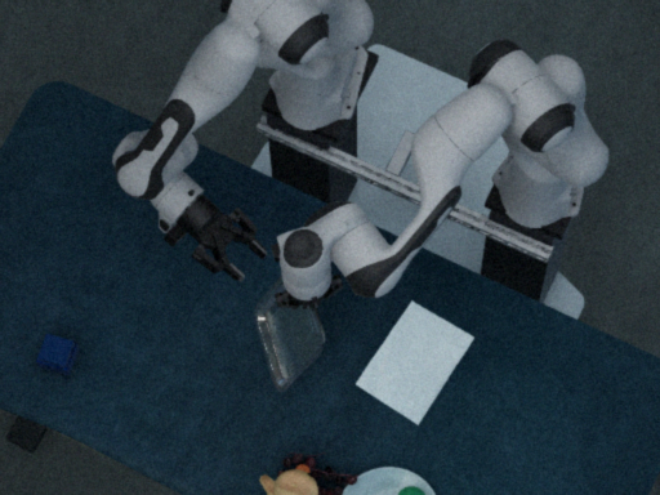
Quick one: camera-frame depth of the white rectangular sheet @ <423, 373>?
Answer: 4.78 m
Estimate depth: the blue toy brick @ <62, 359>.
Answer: 4.74 m
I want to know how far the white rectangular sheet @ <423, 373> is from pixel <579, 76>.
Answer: 0.78 m
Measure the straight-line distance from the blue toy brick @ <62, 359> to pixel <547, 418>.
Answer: 0.96 m
